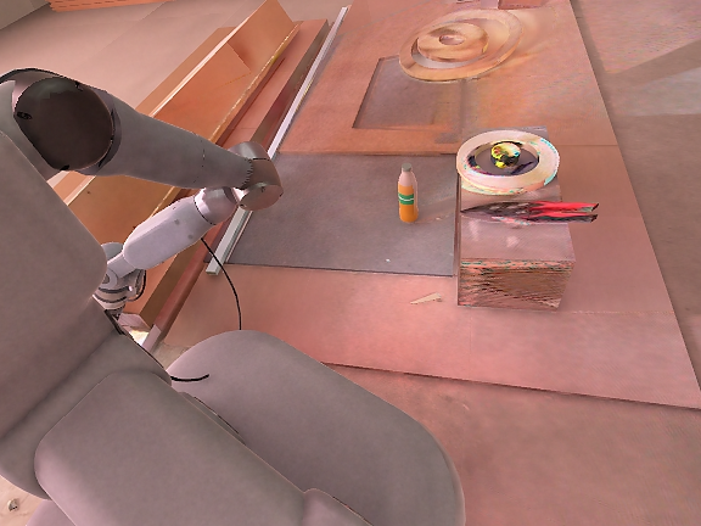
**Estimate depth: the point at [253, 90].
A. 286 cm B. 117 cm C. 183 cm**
C

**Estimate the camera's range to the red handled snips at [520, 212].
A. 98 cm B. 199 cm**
A

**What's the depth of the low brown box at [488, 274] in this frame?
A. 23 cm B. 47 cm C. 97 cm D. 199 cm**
C

